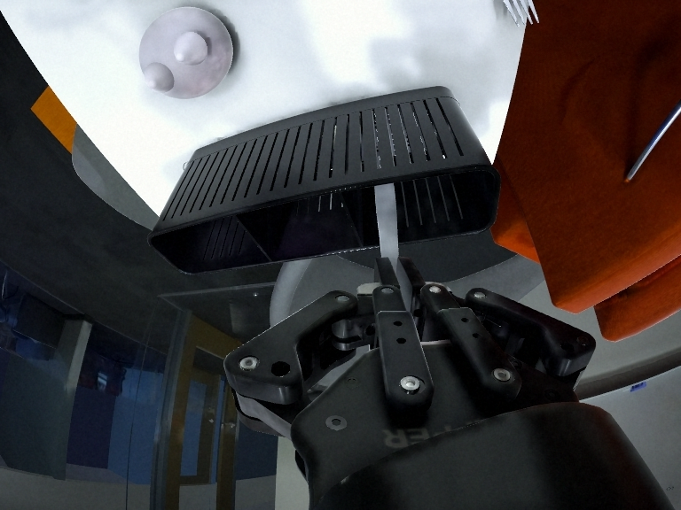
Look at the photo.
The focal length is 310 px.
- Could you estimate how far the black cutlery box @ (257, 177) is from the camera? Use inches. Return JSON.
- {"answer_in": 8.2}
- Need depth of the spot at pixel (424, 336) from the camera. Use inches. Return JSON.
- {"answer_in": 4.7}
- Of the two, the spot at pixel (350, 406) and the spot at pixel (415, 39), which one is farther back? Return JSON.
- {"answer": "spot at pixel (415, 39)"}
